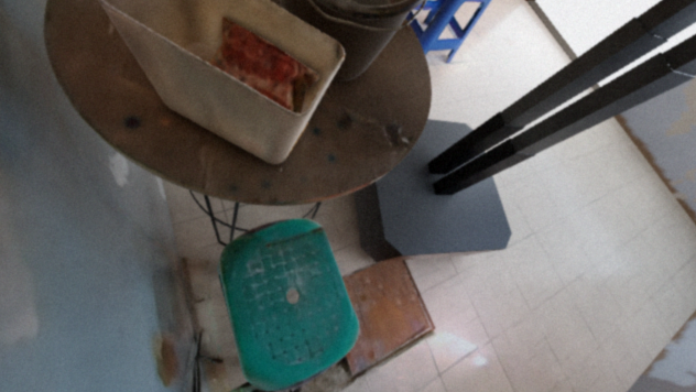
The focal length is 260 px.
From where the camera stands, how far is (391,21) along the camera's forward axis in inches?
12.45

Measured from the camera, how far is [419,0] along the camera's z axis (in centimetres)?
30.0

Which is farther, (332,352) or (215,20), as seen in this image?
(332,352)

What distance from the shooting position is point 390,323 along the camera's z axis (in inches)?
42.83

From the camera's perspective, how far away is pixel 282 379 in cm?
50.1

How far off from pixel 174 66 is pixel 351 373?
3.583ft

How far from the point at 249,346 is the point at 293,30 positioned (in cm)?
53.5

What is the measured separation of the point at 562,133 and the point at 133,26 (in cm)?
87.5

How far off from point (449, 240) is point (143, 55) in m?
1.037

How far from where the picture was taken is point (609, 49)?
0.594 m

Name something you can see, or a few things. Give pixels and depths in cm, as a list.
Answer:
- green plastic stool (258, 258): 55.2 cm
- cream rectangular tub (165, 26): 27.1 cm

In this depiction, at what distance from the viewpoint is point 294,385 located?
0.512 m

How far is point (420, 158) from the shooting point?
112.6cm

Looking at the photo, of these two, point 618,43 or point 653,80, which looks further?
point 618,43

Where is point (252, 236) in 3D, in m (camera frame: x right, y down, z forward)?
(-0.215, 0.091, 0.566)

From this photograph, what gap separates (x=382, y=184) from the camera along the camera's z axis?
1012mm

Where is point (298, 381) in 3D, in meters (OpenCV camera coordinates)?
(-0.098, 0.367, 0.510)

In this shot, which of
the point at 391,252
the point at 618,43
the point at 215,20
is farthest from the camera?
the point at 391,252
